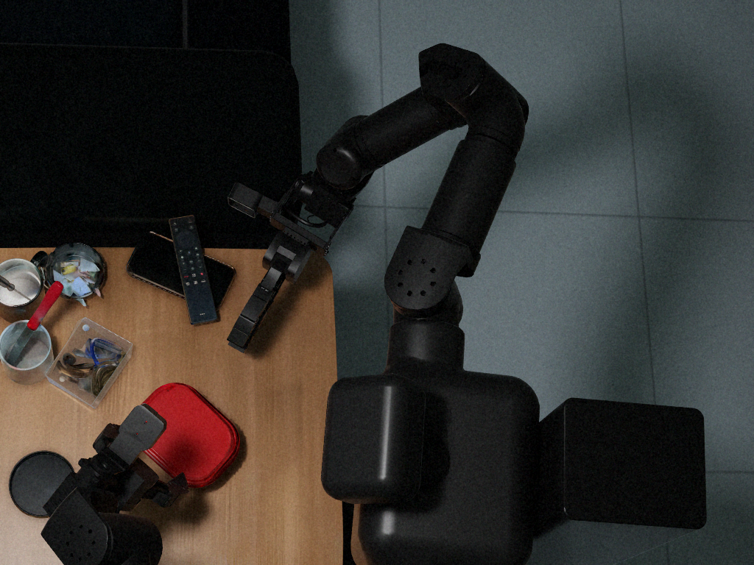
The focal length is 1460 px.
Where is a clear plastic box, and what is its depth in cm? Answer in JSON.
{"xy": [83, 329], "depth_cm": 228.7}
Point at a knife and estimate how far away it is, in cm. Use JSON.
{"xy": [20, 345], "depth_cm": 220.0}
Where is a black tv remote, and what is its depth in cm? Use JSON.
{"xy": [184, 255], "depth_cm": 232.8}
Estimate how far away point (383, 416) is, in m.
1.704
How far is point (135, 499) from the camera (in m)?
1.951
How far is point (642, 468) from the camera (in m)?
1.760
